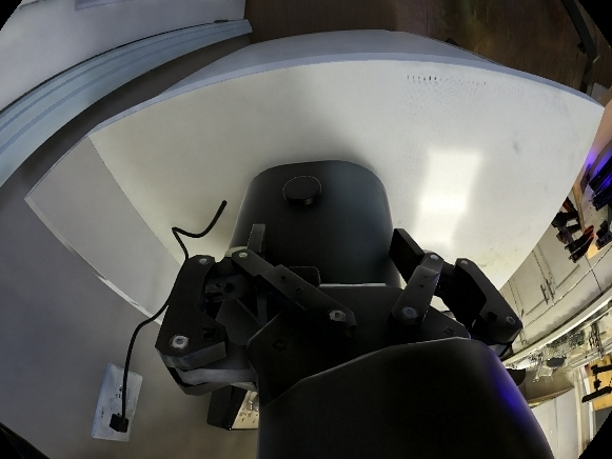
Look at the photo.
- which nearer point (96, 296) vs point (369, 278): point (369, 278)
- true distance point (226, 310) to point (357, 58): 20.5 centimeters
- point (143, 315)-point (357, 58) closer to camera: point (357, 58)
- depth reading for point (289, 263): 15.4 centimeters
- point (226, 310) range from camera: 14.4 centimeters
